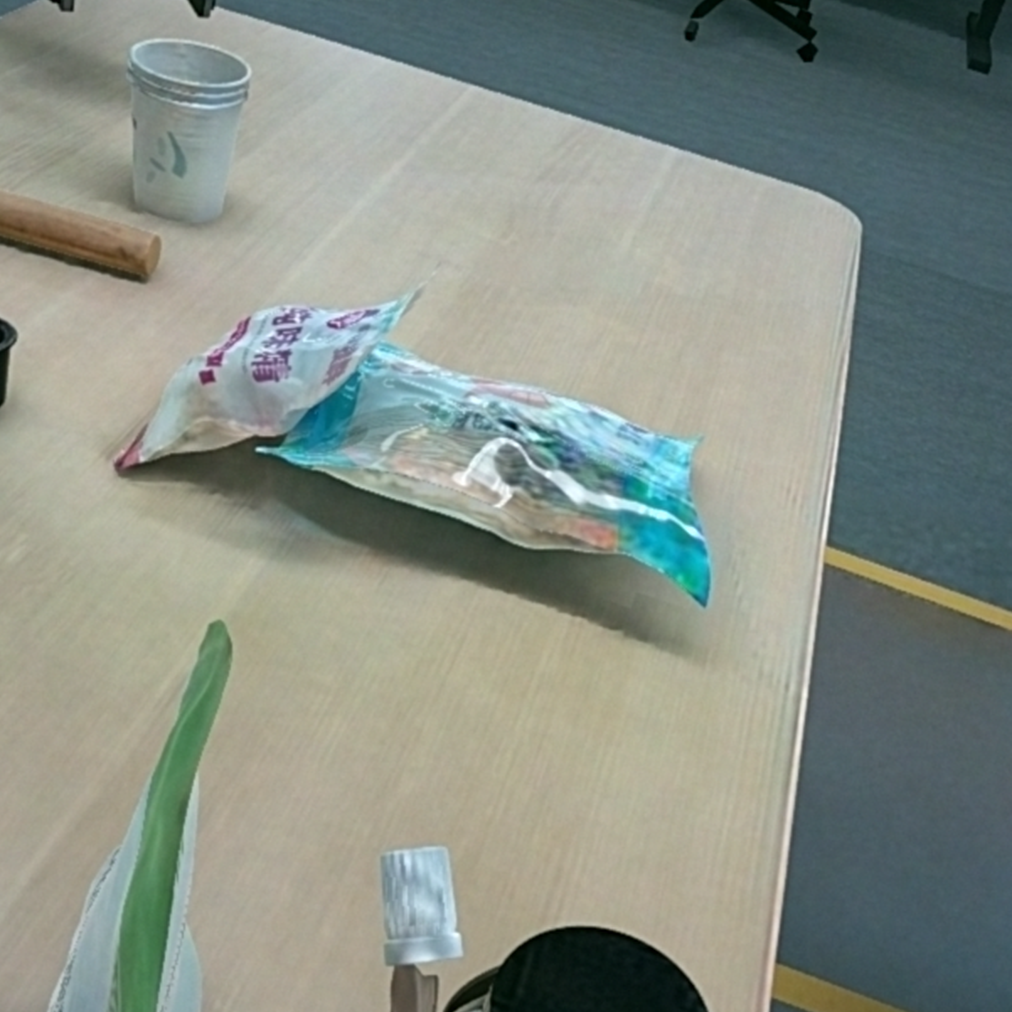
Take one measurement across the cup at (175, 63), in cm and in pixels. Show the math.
Actual size ≈ 7.2 cm
Edge pixels: (129, 56), (250, 76)
Size in pixels = √((250 - 129)² + (76 - 56)²) = 123 px
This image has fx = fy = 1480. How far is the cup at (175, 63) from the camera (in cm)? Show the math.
Distance from the camera = focal length × actual size / size in pixels = 1480 × 7.2 / 123 = 86.6 cm
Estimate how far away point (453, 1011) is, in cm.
45.6
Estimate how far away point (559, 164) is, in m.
1.18
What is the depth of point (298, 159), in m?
1.07
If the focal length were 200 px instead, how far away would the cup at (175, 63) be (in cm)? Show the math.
Distance from the camera = focal length × actual size / size in pixels = 200 × 7.2 / 123 = 11.7 cm
